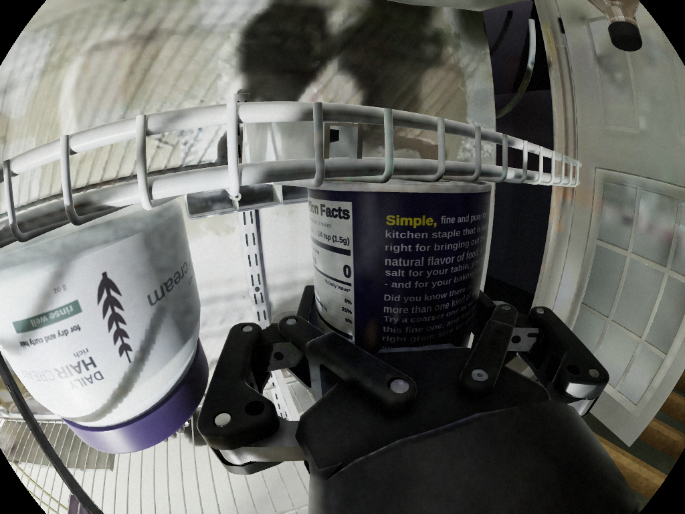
Estimate the camera's range to pixel <442, 156>. Round it. Say it as you would aloud. Answer: nine centimetres
the depth at pixel <277, 70>? Round it. Say it as you would aloud. Answer: thirty-three centimetres
What's the range from the camera to pixel <635, 181>? Round it. Say it as you would aloud. Answer: fifty-six centimetres
What's the depth to pixel <543, 292>? Round it. Say it as you would aloud. Answer: one hundred fourteen centimetres
Give me the depth of pixel <402, 363>. Round it. Say it as you would aloud. Answer: nine centimetres
Need depth of pixel <421, 154> from the camera. Round it. Say it as you would aloud. Answer: forty-eight centimetres
